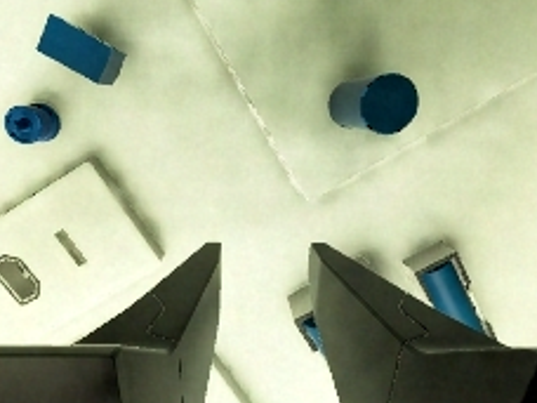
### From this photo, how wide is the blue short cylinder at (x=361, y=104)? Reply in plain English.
Approximately 15 millimetres.

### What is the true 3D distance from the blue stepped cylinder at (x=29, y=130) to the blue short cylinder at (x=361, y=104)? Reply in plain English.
Around 115 millimetres, point to point.

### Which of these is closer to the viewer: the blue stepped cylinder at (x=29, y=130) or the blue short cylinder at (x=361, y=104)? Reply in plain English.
Looks like the blue short cylinder.

